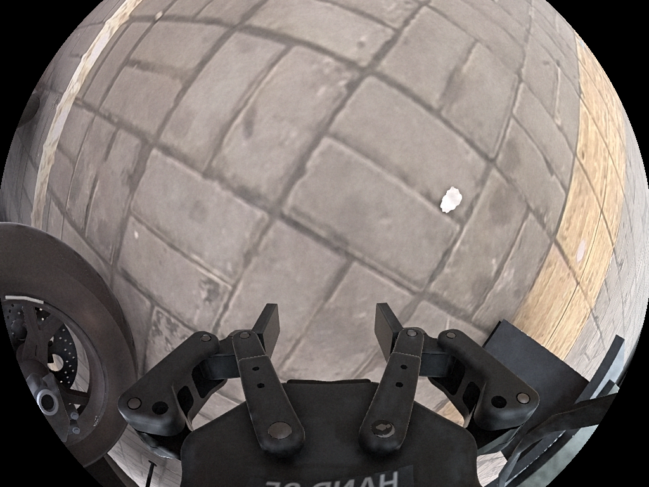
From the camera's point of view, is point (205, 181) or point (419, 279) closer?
point (205, 181)

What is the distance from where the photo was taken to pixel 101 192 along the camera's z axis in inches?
8.90

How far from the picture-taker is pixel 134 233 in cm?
23.9

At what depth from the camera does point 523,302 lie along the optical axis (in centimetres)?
26.7

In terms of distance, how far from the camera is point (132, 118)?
0.688 feet

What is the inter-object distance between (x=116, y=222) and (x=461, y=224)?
1.566 ft

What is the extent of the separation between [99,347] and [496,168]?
2.001 ft

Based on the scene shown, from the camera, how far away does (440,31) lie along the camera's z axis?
0.195m

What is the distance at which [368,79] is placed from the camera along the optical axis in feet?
0.700

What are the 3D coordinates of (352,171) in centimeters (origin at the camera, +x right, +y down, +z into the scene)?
(3.0, -7.7, 23.3)

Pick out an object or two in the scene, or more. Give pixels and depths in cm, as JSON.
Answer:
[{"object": "white paper scrap", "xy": [450, 203], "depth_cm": 23.7}]

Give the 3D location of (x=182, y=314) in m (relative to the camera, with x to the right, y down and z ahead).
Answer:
(-0.194, 0.098, 0.259)

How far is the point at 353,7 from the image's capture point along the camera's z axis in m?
0.190

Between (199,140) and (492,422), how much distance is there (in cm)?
32.2

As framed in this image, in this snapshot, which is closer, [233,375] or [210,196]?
[233,375]

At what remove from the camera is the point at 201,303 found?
0.839 ft

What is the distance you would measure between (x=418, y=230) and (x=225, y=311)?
0.253 metres

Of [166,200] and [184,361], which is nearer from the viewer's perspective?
[184,361]
